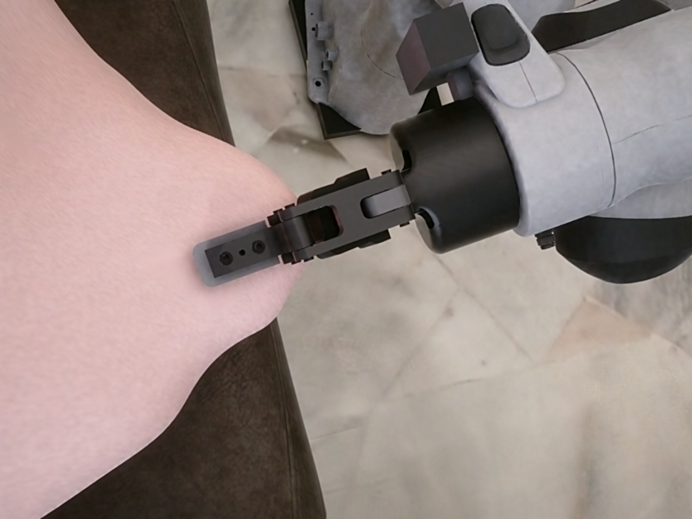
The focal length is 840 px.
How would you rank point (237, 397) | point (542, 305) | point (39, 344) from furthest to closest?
point (542, 305)
point (237, 397)
point (39, 344)

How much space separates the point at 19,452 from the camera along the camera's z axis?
15.04 inches

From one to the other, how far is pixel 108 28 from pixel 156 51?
0.038m

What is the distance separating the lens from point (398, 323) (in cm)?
109.7

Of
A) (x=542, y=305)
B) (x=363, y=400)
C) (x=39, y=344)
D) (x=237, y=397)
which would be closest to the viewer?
(x=39, y=344)

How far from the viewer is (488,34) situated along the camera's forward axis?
0.416 meters

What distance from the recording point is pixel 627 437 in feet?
3.731

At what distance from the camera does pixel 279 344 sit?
0.661m

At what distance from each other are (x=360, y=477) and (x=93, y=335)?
0.707 meters

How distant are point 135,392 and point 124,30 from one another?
334mm

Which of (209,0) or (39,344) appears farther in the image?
(209,0)

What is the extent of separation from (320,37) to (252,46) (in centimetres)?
10.5

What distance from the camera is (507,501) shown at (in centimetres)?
108.0

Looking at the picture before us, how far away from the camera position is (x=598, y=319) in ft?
3.823

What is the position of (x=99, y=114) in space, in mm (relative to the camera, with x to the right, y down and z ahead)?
(-121, -71, 412)

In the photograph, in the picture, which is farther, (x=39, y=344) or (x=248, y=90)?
(x=248, y=90)

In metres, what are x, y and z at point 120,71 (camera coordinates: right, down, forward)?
(-0.166, -0.139, 0.617)

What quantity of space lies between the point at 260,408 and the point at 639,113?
1.112 ft

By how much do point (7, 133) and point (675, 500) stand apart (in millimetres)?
1028

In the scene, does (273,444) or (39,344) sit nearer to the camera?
(39,344)

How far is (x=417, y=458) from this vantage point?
1.065m

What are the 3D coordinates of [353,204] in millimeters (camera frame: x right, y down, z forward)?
(3, -25, 379)

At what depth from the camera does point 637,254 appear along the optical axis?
521 mm
